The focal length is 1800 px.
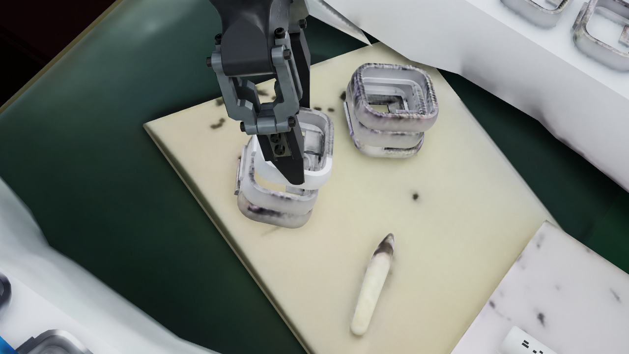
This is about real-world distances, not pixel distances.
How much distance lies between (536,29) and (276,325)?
27.2 cm

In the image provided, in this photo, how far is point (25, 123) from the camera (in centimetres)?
100.7

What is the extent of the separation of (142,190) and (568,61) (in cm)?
28.3

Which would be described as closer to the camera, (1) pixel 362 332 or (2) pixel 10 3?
(1) pixel 362 332

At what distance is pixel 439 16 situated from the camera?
1.107 m

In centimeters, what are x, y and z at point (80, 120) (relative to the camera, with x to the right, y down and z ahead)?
(-13.3, -3.2, 102.0)

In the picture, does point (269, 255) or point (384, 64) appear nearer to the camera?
point (269, 255)

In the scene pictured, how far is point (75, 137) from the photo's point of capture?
1.011 metres

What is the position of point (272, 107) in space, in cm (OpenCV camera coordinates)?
(-2.1, -3.5, 90.5)

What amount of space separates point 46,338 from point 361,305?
21.1 centimetres

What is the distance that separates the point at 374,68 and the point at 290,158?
0.124 m

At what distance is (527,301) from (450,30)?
0.636ft

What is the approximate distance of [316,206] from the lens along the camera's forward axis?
3.364ft

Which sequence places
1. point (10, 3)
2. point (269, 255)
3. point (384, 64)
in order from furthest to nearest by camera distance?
point (10, 3)
point (384, 64)
point (269, 255)

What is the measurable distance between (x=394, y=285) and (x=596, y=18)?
0.245m

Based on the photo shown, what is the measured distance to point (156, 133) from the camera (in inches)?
40.37

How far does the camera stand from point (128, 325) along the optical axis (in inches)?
35.15

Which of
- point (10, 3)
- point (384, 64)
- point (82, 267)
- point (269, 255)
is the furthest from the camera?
point (10, 3)

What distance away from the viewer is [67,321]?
2.808 feet

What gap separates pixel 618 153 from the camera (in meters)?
1.084

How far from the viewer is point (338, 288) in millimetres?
995

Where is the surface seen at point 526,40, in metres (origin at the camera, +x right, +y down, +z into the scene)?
(0.130, -0.084, 1.106)

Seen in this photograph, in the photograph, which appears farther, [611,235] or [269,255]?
[611,235]
